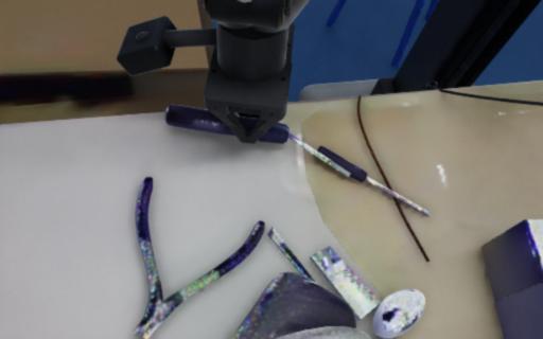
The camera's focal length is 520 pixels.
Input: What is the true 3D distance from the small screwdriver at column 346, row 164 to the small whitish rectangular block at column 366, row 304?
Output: 0.137 meters
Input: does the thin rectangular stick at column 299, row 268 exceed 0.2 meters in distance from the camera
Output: yep
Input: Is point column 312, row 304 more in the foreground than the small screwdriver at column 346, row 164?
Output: yep
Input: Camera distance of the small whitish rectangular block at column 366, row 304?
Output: 0.460 meters
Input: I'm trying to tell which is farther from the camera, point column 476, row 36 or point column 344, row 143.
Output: point column 476, row 36
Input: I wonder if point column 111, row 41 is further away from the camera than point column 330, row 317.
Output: yep
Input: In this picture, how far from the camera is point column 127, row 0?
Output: 0.958 meters
